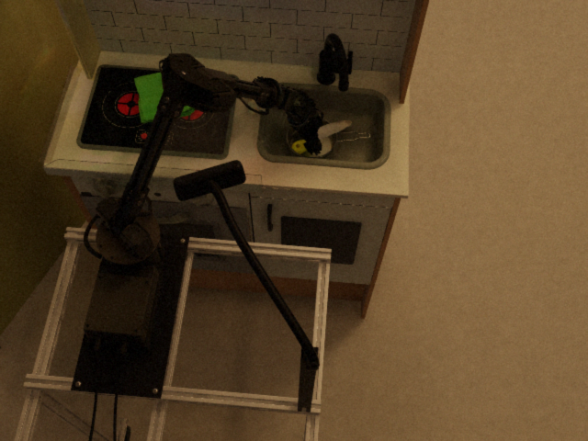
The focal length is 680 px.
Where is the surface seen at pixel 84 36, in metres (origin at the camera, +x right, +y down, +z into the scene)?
(-0.389, -0.341, 1.253)

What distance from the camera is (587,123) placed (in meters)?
2.111

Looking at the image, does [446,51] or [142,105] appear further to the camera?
[446,51]

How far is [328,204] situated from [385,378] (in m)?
0.658

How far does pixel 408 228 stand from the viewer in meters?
1.935

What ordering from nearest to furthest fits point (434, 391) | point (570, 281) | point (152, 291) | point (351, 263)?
point (152, 291) < point (351, 263) < point (434, 391) < point (570, 281)

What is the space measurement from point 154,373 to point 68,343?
812 mm

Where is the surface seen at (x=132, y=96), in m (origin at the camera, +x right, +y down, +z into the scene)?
(-0.308, -0.238, 1.292)

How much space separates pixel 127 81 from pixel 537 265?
1.221 meters

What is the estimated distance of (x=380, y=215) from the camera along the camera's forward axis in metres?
1.290

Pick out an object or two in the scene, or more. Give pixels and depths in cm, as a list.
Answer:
- yellow handled toy knife (339,127): 130.3 cm

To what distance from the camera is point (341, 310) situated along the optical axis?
1.818 meters

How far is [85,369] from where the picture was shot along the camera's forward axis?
3.459 ft

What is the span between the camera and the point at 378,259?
57.73 inches

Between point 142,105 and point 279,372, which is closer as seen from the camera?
point 142,105

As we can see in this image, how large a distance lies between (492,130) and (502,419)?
88.0cm

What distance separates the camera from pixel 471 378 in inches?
68.28

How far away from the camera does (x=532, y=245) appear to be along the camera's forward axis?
1912 mm
